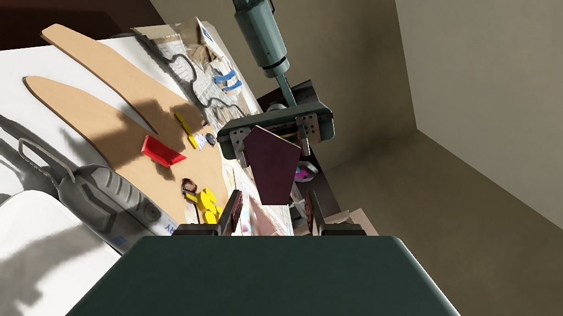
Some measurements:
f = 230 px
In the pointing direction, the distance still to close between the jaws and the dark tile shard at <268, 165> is 2.6 centimetres.
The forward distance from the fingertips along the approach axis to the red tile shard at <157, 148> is 10.6 centimetres.
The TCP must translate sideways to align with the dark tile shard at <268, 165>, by 0.6 centimetres to the left.
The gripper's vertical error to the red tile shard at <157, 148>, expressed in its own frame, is 1.7 centimetres up.
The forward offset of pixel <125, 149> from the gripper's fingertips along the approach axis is 6.1 centimetres.
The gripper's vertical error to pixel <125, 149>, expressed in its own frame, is 2.9 centimetres up.
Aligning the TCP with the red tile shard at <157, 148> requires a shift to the left.
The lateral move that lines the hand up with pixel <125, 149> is 16.9 centimetres to the left.
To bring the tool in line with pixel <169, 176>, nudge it left.
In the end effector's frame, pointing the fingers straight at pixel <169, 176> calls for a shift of 14.4 centimetres to the left and 2.1 centimetres down.
